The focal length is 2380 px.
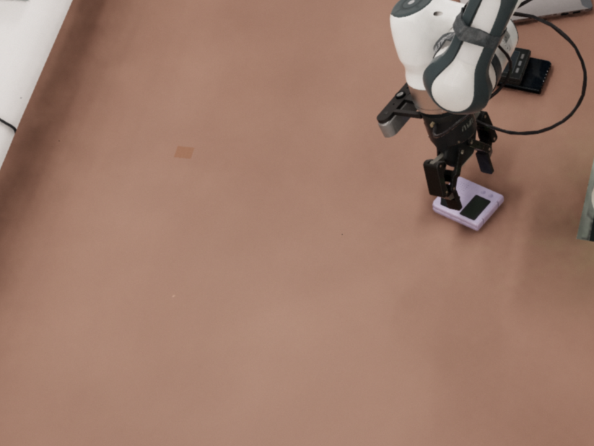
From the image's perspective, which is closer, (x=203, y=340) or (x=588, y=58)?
(x=203, y=340)

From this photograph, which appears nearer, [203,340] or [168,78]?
[203,340]

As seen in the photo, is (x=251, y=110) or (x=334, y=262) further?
(x=251, y=110)

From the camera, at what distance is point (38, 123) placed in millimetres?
3885

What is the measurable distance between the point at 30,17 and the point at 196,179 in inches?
20.56

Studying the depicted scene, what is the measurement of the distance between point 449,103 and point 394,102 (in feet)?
0.769

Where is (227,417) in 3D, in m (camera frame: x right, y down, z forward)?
(-0.101, 0.281, 3.430)

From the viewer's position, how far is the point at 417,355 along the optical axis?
3481mm

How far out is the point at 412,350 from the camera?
3.489 metres

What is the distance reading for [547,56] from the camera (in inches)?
153.45

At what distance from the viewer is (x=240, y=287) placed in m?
3.601

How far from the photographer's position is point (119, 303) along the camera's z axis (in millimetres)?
3600

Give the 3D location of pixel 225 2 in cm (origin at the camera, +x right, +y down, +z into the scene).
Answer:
(-12.2, -37.5, 405.4)

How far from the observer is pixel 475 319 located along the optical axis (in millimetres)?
3519

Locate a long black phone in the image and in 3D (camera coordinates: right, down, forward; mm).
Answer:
(540, 70), at (394, -246, 3856)

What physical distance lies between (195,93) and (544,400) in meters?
0.859

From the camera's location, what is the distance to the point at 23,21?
408.2 cm

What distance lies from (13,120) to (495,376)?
0.971 m
